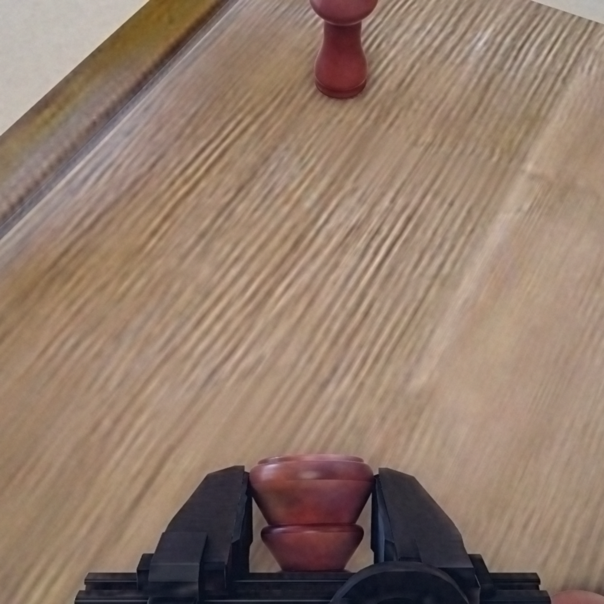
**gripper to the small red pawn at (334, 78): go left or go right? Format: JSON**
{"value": "right"}

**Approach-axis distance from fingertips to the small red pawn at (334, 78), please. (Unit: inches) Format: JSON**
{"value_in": 6}

